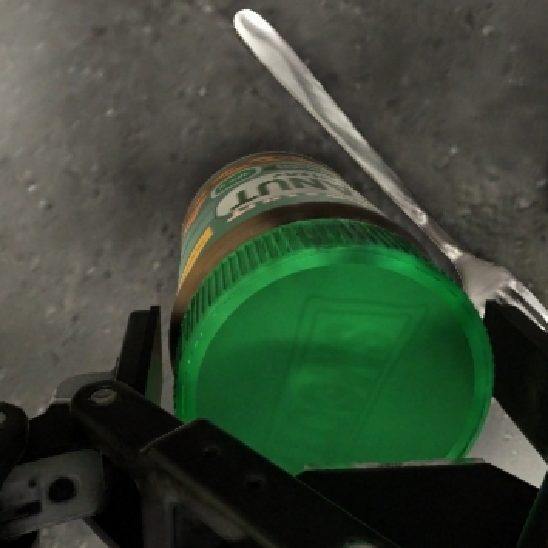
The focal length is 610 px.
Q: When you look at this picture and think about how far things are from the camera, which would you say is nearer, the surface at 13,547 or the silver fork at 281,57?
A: the surface at 13,547
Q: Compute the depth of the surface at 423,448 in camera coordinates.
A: 142 mm
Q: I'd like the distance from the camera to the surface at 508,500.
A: 93 mm
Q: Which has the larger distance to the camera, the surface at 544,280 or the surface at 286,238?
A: the surface at 544,280
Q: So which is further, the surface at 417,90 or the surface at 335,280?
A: the surface at 417,90
